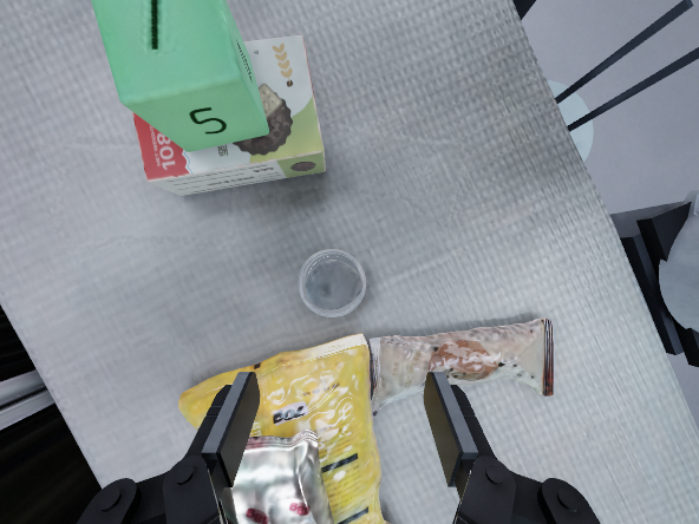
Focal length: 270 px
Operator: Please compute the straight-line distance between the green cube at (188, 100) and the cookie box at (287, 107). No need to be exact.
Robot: 3 inches.
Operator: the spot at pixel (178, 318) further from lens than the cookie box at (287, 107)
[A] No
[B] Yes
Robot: B
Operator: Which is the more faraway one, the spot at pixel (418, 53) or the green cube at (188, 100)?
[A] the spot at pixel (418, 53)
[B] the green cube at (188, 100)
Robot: A
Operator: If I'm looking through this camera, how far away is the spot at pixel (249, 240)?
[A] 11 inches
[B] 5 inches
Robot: A
